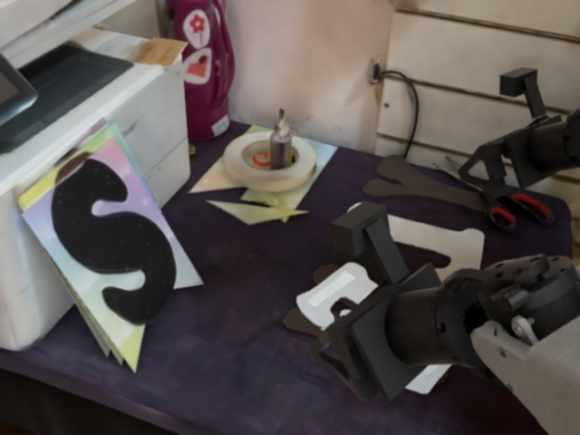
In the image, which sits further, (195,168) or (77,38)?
(195,168)

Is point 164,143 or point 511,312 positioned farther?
point 164,143

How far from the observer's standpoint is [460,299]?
1.511 ft

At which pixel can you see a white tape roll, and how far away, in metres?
[301, 158], 0.985 metres

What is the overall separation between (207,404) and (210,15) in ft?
1.797

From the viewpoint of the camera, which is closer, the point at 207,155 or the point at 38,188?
the point at 38,188

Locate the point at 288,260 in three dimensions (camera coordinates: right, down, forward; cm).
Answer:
(-0.2, 5.5, 84.0)

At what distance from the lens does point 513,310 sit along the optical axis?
1.274 feet

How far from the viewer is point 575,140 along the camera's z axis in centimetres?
73.9

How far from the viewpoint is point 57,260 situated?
637 mm

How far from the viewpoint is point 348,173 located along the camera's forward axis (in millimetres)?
995

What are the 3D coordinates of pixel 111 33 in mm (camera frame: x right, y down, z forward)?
(-237, -244, 872)

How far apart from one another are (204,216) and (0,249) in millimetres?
323

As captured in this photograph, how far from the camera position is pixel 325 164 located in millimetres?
1008

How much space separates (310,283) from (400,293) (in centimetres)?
29.8

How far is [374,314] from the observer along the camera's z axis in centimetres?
50.0

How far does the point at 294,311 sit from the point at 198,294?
0.118 meters

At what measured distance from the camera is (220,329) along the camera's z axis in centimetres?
74.6
